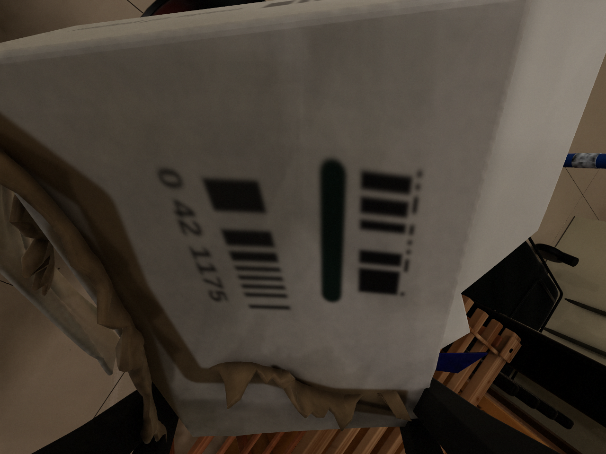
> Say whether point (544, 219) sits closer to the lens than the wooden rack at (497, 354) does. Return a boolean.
false
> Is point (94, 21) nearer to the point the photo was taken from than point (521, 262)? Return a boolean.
true
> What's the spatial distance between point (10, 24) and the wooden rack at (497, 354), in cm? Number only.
100
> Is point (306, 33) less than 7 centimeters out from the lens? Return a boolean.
true
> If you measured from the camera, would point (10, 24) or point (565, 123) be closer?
point (565, 123)
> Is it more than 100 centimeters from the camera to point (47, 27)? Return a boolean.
false
